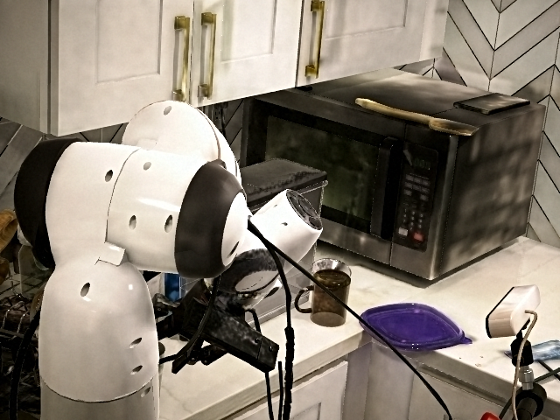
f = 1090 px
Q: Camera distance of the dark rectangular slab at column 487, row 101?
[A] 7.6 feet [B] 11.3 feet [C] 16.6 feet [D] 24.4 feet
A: A
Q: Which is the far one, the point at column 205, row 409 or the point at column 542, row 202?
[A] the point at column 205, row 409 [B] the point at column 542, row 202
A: B
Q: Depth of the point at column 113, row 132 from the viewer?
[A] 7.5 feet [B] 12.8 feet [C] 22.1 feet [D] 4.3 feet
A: A
